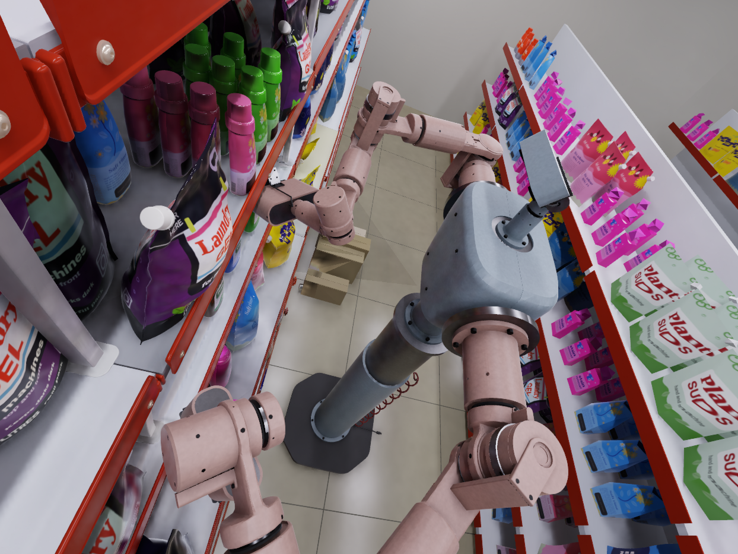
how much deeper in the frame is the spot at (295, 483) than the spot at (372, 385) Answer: About 46.0 centimeters.
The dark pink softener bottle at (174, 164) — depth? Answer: About 56.1 centimeters.
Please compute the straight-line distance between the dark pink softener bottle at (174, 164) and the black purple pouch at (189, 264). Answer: About 28.5 centimeters.
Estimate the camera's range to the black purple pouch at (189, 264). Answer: About 37.0 centimeters.
